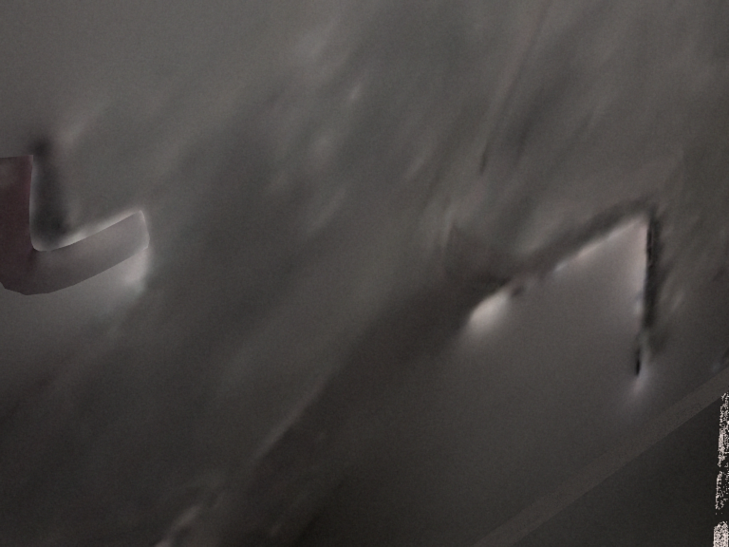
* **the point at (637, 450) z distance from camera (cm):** 75.8
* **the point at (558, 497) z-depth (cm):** 72.6
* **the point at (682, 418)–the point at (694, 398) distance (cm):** 1.1
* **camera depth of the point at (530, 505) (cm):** 71.3
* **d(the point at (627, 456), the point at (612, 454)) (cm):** 1.2
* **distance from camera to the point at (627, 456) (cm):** 75.4
